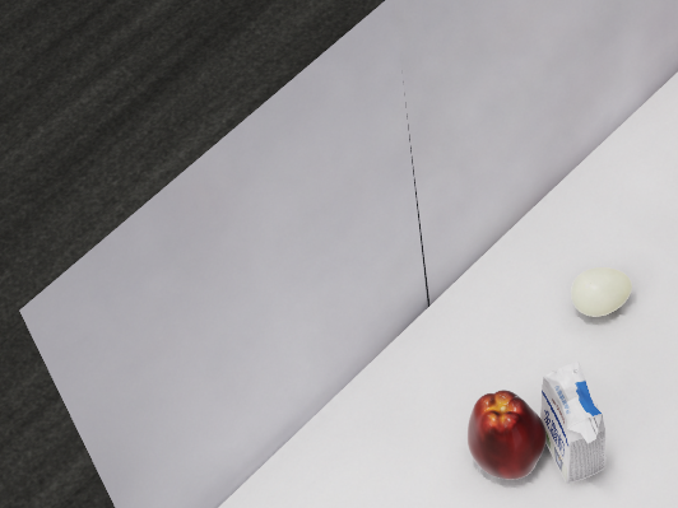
What's the z-distance of the pale egg at pixel (609,289) from the camera, in m?
1.84

closer one? the spot at pixel (193,415) / the spot at pixel (52,127)
spot at pixel (193,415)

Is the spot at pixel (431,497) more than 3.9 m from where the picture was taken?
Nope

Give me the depth of the dark red apple at pixel (514,439). Answer in m.
1.73

